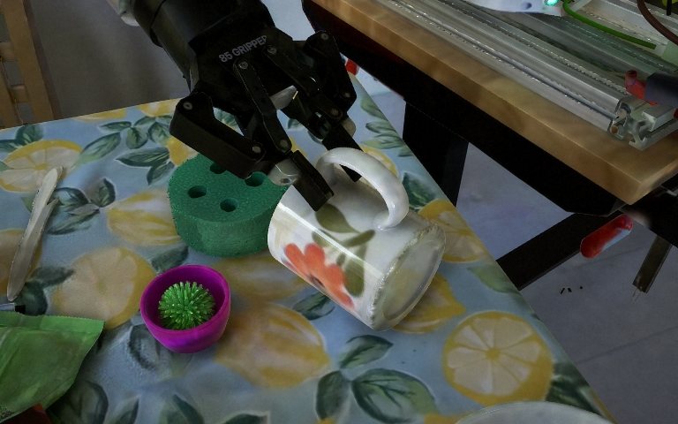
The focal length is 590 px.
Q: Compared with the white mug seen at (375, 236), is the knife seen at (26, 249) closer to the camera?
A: No
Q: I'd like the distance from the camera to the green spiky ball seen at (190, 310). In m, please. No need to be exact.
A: 0.39
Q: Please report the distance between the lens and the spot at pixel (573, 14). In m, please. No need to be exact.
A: 0.65
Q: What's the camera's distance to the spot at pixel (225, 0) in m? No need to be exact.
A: 0.36
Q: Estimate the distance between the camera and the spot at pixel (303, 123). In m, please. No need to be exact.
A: 0.41
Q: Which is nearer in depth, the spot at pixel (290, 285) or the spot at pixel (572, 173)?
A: spot at pixel (290, 285)
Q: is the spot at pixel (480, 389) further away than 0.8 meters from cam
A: No
